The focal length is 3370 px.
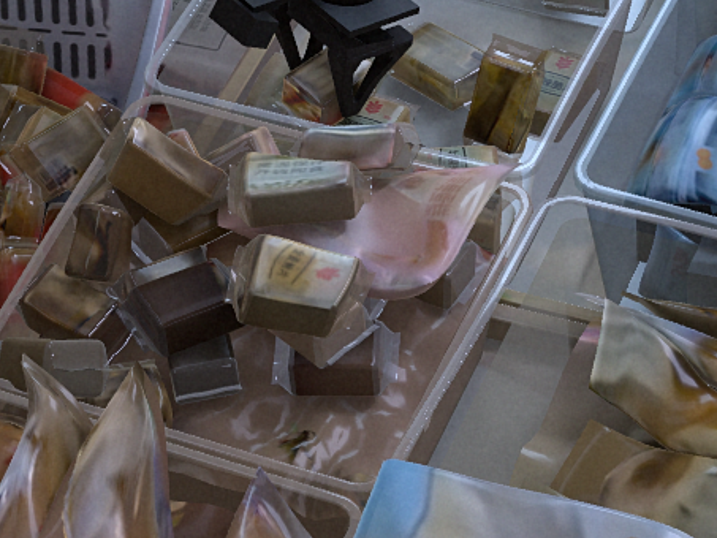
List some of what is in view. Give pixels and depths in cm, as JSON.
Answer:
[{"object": "blue sachet", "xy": [701, 155], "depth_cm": 241.3}, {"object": "clear bin", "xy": [618, 141], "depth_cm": 240.1}]

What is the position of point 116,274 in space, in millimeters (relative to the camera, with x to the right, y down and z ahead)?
(-163, 4, 2274)

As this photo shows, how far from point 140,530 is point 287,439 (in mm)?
185

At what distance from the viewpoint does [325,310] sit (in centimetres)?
217.6

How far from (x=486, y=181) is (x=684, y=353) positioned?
17.7cm

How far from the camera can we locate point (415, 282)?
2.21 m

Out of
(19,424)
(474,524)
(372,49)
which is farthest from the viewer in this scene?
(372,49)

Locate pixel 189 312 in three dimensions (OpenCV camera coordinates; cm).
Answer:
(-11.1, 2.9, 221.0)

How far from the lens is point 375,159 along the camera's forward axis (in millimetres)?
2289

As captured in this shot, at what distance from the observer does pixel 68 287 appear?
2271mm

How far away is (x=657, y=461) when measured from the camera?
2.21m

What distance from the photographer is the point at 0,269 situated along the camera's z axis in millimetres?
2557

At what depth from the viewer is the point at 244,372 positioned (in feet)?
7.40

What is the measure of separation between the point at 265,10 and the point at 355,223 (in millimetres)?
216

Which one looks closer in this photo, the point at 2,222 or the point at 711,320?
the point at 711,320

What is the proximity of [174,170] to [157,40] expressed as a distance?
1.386 feet

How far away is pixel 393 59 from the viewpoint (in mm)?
2475

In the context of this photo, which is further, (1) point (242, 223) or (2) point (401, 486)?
(1) point (242, 223)
